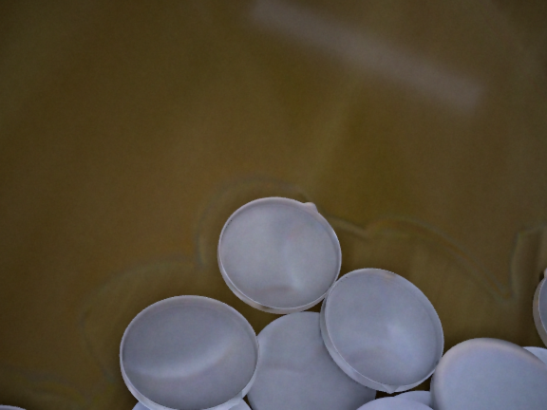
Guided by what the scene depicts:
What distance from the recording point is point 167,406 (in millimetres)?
306

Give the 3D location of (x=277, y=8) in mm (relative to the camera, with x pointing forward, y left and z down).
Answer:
(435, -2, -105)

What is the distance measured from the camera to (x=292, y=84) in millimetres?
411

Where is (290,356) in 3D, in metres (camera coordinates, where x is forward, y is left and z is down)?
(0.332, -0.007, 0.062)

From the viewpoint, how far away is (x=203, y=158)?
0.38m

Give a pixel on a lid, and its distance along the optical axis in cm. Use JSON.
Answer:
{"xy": [200, 334], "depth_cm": 33.1}

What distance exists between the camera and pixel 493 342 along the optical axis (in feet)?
1.13

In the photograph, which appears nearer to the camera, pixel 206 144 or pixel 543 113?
pixel 206 144

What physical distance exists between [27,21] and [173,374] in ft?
0.65

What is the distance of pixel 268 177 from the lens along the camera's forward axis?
381 millimetres

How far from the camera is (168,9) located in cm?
42.1

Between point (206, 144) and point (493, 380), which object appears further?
point (206, 144)

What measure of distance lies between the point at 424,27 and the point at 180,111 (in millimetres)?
148

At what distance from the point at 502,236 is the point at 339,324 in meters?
0.10

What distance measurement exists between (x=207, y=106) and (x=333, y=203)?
0.08m

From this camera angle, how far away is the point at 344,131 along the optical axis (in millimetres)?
402

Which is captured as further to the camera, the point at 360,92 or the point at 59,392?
the point at 360,92

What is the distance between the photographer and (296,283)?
13.96 inches
